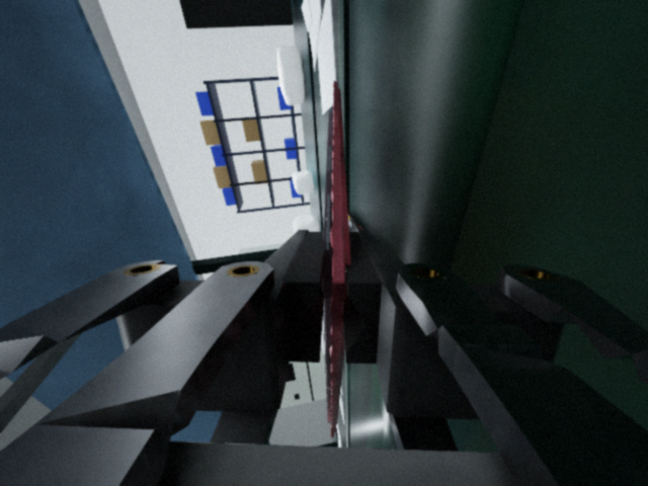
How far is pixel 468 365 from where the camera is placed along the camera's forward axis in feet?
0.079

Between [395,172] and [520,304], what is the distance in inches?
8.95

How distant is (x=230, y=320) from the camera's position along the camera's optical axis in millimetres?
30

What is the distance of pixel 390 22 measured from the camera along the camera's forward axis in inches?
8.57

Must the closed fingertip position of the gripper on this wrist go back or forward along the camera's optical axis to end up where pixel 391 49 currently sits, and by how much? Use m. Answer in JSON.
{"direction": "forward", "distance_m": 0.116}

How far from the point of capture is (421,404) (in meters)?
0.047

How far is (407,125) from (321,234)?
0.168 metres

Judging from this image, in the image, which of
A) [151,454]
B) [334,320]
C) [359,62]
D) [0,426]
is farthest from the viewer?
[0,426]

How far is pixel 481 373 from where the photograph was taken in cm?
2.2

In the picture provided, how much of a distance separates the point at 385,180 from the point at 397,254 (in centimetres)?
8.6

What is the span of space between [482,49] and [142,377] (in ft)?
0.606

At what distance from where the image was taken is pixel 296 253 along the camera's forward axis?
0.240 ft

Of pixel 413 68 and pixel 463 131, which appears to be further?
pixel 413 68

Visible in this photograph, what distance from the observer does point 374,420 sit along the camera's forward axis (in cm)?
51.3

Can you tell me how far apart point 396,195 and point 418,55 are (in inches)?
4.61

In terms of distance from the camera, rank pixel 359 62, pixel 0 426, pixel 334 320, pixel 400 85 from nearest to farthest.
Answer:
pixel 334 320
pixel 400 85
pixel 359 62
pixel 0 426

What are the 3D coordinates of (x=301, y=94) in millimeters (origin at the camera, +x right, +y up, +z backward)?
(-78, 510, -831)

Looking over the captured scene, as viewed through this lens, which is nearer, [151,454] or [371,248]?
[151,454]

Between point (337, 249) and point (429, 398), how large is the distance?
1.46 inches

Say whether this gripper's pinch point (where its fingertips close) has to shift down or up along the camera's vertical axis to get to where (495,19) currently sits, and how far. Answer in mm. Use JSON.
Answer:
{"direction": "up", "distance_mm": 115}

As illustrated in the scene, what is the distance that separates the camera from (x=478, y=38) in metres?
0.129

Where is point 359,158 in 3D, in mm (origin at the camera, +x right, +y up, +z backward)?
(53, 126, -360)

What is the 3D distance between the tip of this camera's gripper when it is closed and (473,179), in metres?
0.105

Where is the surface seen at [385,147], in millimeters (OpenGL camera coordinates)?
(67, 105, -265)

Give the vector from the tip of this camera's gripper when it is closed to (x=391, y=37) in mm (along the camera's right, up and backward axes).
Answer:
(57, 192, -113)

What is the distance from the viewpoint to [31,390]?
540 mm

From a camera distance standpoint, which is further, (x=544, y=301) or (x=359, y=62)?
(x=359, y=62)
